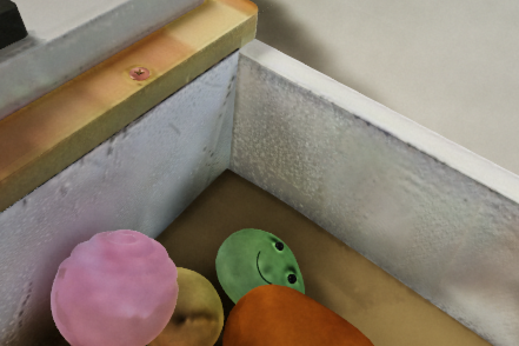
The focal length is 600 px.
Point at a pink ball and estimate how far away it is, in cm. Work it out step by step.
Location: (93, 293)
Endpoints: (52, 293), (177, 293)
Size in pixels = 177 − 52 = 125 px
True size ≈ 4.0 cm
Depth = focal length × true size ÷ size in pixels = 600 × 4.0 ÷ 125 = 19.2 cm
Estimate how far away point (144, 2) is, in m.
0.218
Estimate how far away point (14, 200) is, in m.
0.175
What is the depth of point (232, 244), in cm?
22.6
